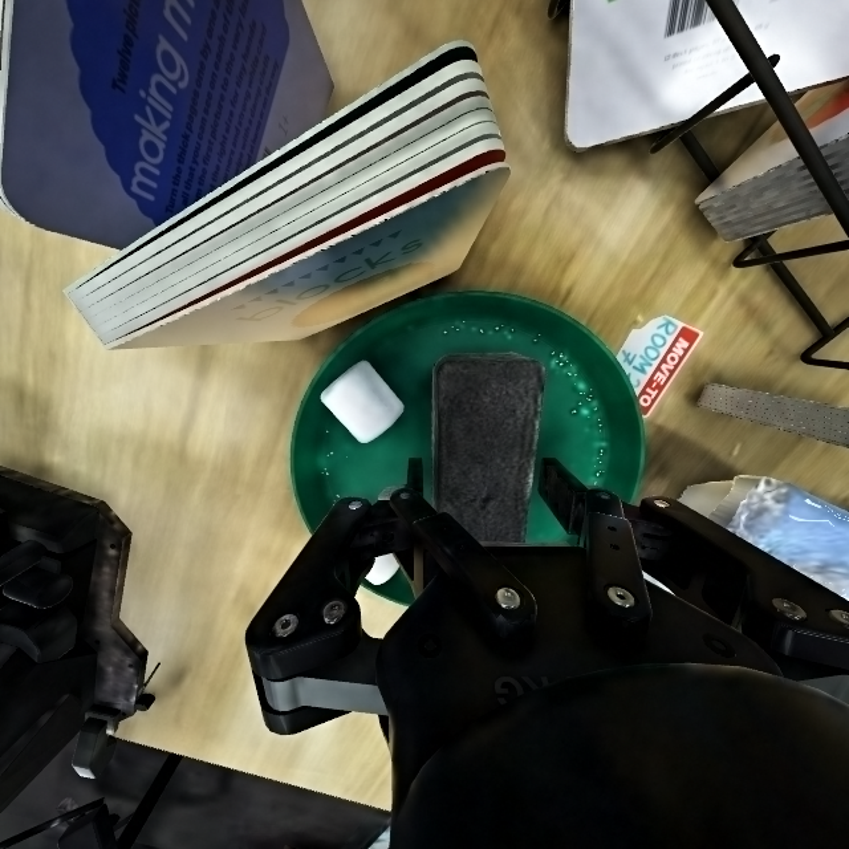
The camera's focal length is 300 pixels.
In reality, the white marshmallow at (x=354, y=405) is 2.8 cm wide.
The estimated depth of the white marshmallow at (x=354, y=405) from the camera is 13.5 cm.
From the white marshmallow at (x=354, y=405) to the black block at (x=466, y=487) it is 6.6 cm.
